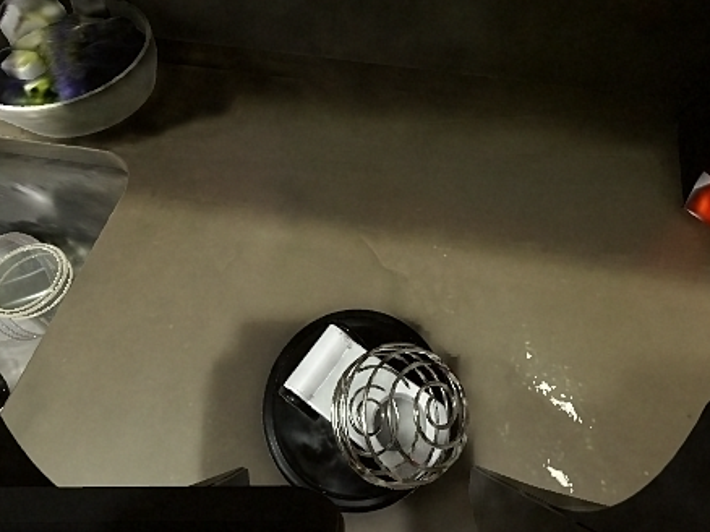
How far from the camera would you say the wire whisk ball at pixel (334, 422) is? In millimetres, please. 170 mm
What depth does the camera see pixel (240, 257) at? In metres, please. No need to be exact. 0.28 m
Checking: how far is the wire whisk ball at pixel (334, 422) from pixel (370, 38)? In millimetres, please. 301 mm
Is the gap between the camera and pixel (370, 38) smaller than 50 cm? yes
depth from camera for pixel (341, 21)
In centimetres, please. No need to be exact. 33 cm
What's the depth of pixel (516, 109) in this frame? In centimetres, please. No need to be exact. 34 cm
